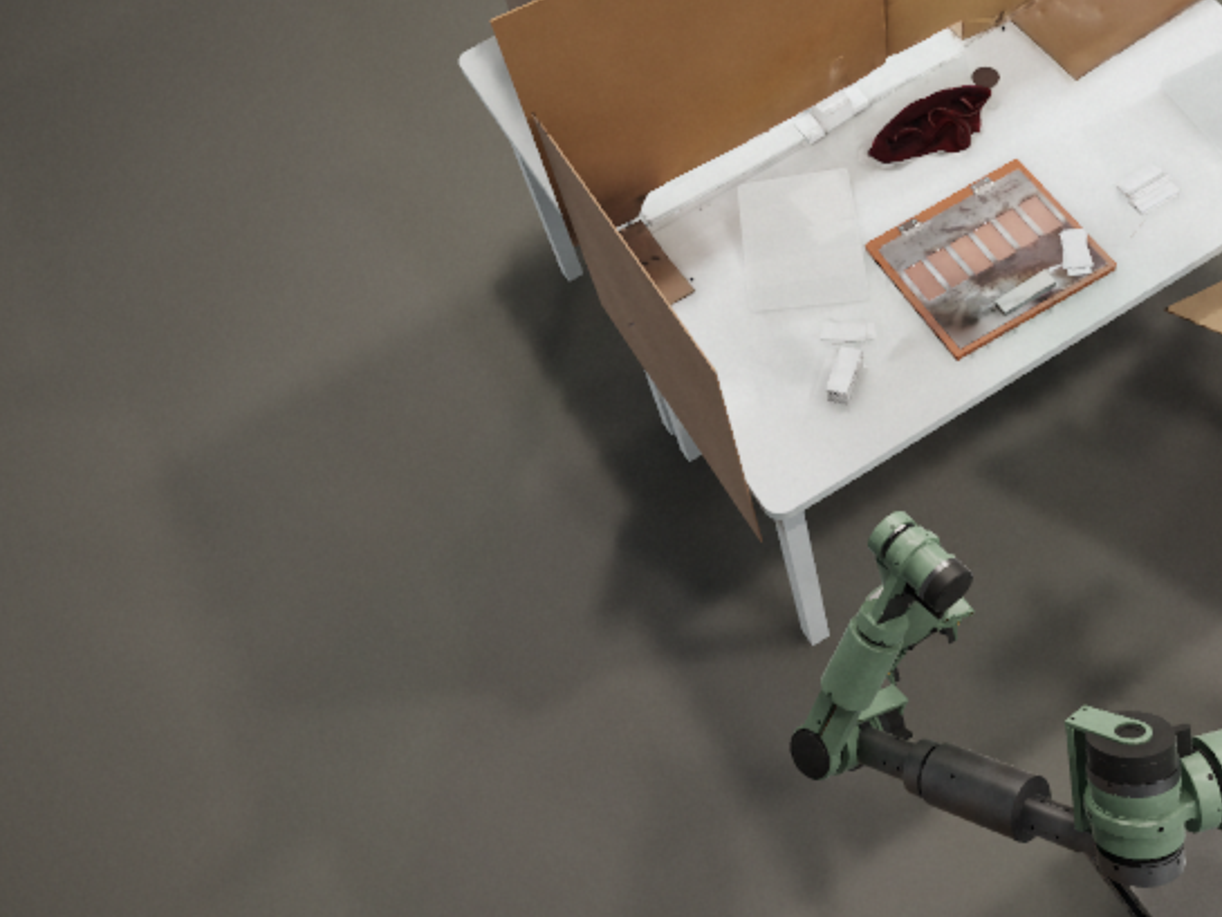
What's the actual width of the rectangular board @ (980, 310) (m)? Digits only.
0.31
